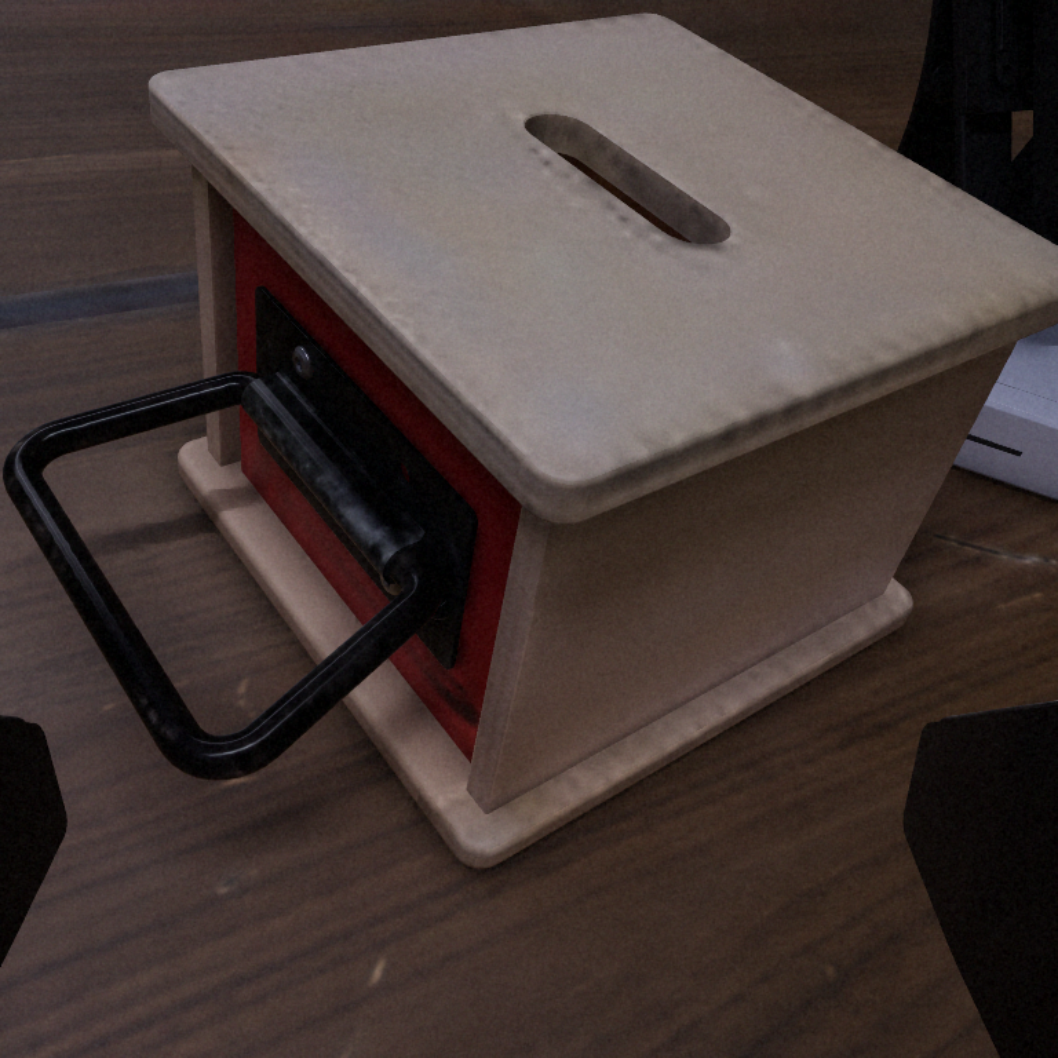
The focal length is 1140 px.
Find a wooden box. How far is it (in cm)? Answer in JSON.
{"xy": [805, 291], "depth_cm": 21.7}
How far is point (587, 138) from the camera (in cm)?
25.9
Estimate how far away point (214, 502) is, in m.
0.298
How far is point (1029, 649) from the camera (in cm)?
31.7
